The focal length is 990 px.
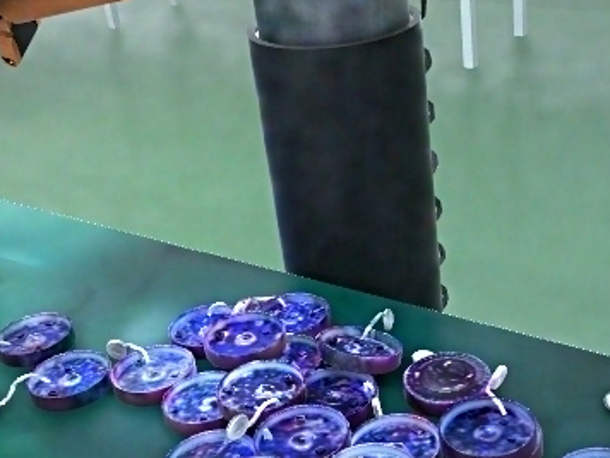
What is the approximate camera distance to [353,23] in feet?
2.734

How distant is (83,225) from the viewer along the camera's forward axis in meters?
1.007

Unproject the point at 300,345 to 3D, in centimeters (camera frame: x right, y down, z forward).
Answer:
(-0.3, 8.8, 74.8)

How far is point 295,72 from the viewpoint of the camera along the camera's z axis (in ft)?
2.787

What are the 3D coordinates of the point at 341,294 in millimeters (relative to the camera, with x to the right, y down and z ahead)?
(31, 54, 821)

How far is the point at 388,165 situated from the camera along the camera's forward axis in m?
0.885

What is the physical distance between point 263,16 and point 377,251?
232 millimetres

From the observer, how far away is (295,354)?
2.423 feet

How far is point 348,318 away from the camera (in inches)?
30.93

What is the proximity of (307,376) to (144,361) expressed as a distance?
0.432 feet

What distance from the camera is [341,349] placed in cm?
71.3

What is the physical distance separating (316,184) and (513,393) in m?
0.301

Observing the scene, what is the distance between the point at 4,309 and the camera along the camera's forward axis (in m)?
0.872

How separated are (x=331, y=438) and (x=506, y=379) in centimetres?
14.1

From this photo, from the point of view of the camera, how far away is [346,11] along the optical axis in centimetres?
82.8

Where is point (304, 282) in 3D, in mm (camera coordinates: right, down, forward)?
(0, 45, 847)

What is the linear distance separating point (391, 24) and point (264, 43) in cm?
10.9
